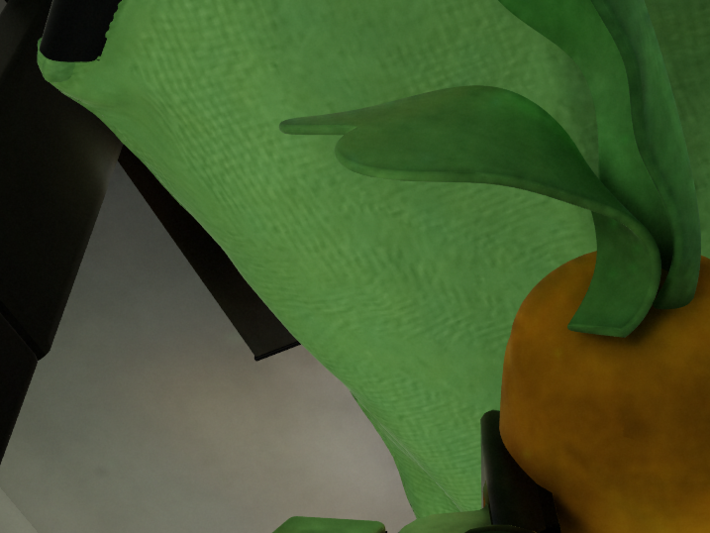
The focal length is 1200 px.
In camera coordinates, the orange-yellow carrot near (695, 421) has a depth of 12.7 cm.
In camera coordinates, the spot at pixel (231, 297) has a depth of 92.3 cm.
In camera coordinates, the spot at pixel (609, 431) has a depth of 12.9 cm.
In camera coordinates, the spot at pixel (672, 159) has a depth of 11.8 cm.
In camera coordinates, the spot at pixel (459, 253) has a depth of 26.2 cm.
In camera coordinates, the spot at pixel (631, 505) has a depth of 13.2 cm.
